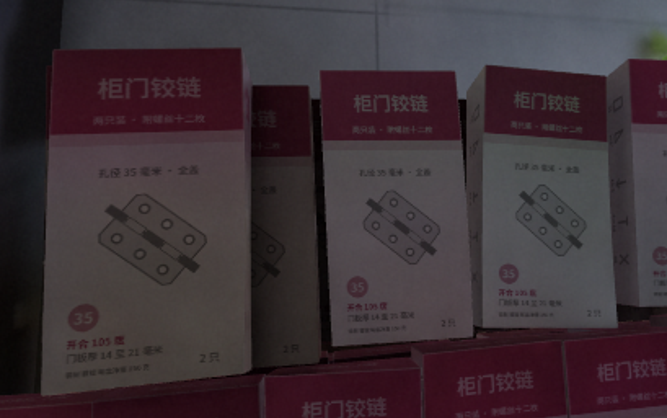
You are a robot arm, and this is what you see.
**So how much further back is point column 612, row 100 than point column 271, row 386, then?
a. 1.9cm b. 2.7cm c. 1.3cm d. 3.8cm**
d

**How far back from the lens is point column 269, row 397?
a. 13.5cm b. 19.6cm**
b

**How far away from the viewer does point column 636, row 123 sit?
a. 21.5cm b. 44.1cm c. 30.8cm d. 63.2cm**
a

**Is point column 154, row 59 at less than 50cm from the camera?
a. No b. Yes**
b

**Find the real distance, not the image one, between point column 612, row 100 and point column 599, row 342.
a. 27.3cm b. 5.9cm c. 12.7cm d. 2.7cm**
c

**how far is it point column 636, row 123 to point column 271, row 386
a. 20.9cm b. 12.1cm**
a

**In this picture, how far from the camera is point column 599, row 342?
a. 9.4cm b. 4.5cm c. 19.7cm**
c

